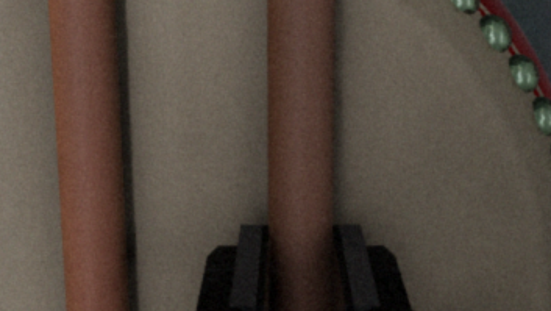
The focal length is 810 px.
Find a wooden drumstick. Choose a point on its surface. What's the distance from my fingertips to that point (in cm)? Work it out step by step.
Where the fingertips would meet: at (300, 276), depth ≈ 18.5 cm
Wooden drumstick: at (85, 2), depth ≈ 18.1 cm
Forward = object depth − fingertip depth = 18.1 − 18.5 = -0.4 cm
Right of the fingertips ≈ -4.8 cm
Down from the fingertips ≈ -6.2 cm
Distance = √(forward² + right² + down²) = √((-0.4)² + (-4.8)² + (-6.2)²) = 7.9 cm
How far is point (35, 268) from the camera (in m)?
0.206
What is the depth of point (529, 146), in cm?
20.3
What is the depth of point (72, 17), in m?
0.181
